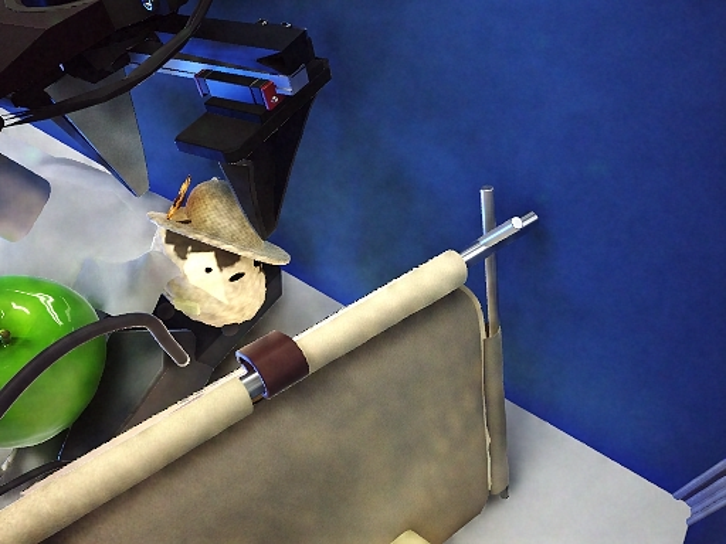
ok so the plush toy at <217, 257> and the flat rectangular panel at <203, 469>, which one is further away from the camera in this shot
The plush toy.

How far is pixel <512, 325> to the flat rectangular panel at <203, 469>, in meters?
About 0.176 m.

Quick one: how much further out is pixel <141, 149> than pixel <687, 296>, in meters?
About 0.071 m.

What is the depth separation between pixel <715, 126> and pixel <626, 527>, the farther of the two, in meters?
About 0.124 m.

What is the distance between the camera and pixel <512, 325>, in meters?
About 0.308 m.

Less than 0.13 m between the lens and pixel <365, 101>?
No.

What's the range from the camera to pixel <63, 452>, in meters?
About 0.302 m.

I'd like to know the distance between the plush toy at <217, 257> and pixel <687, 296>. I need it in meters.
About 0.203 m.

